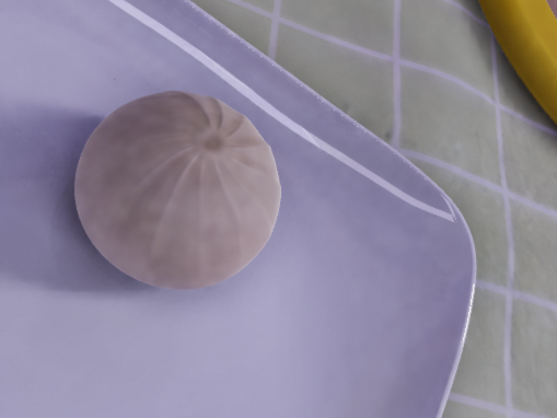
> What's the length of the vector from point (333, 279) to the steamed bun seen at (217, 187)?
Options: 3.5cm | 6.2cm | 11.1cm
6.2cm
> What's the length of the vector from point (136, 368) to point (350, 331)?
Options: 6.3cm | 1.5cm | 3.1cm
6.3cm
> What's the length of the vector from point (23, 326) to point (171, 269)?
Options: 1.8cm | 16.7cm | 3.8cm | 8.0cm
3.8cm
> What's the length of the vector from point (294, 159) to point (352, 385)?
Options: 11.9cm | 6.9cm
6.9cm
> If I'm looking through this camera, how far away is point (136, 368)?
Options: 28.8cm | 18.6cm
18.6cm
